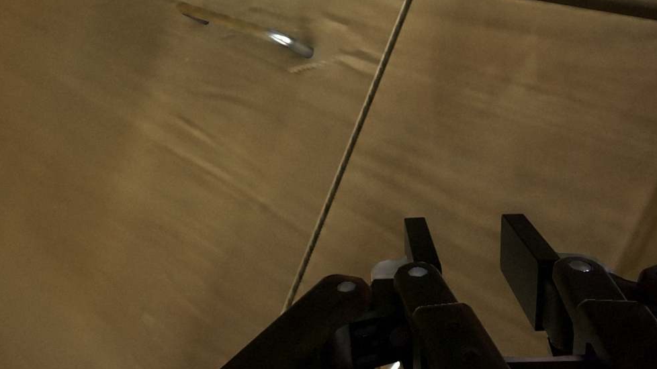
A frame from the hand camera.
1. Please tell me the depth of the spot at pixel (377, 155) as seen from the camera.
247 millimeters
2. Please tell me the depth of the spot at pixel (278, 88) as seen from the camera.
291 millimeters
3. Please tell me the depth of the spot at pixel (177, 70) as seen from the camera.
352 millimeters
